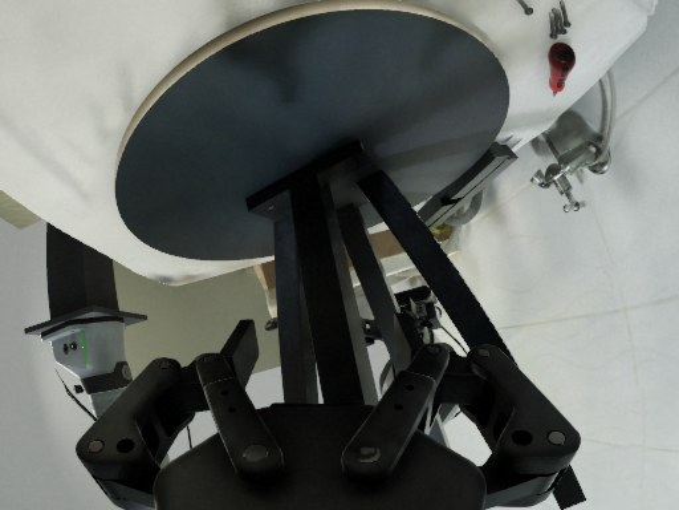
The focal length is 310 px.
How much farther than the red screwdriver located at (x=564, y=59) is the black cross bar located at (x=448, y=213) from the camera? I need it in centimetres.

around 37.6 cm

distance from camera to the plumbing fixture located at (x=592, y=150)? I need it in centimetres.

around 31.6 cm

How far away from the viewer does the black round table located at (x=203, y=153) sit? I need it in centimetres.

around 20.1 cm

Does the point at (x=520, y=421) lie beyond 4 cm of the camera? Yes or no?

yes

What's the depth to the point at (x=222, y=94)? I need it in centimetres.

around 15.6 cm

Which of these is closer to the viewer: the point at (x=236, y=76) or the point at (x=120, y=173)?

the point at (x=236, y=76)

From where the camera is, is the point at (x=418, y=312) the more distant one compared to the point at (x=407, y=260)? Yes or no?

no

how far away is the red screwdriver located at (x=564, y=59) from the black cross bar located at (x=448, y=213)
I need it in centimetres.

around 38.7 cm

